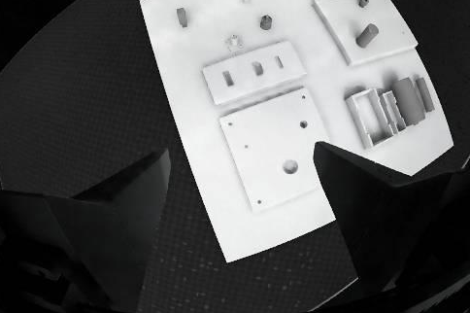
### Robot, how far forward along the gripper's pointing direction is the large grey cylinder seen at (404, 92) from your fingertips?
About 13.4 cm

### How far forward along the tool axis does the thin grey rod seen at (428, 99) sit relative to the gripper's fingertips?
About 14.3 cm

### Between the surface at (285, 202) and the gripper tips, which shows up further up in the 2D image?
The gripper tips

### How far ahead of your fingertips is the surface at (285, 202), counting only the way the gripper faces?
About 9.7 cm

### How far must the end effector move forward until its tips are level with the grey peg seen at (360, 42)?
About 17.9 cm

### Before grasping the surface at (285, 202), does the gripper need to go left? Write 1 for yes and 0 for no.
0

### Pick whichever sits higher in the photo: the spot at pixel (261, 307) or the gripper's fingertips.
The gripper's fingertips

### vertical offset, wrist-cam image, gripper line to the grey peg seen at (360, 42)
6.3 cm up

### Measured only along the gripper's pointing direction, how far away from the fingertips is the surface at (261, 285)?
About 4.6 cm

